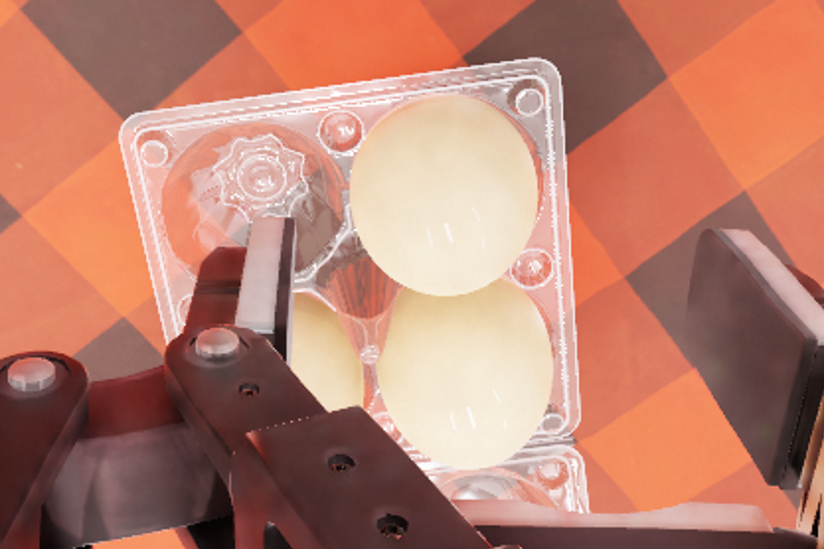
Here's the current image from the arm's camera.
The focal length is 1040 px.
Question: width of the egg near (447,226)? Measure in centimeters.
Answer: Maybe 4.3 cm.

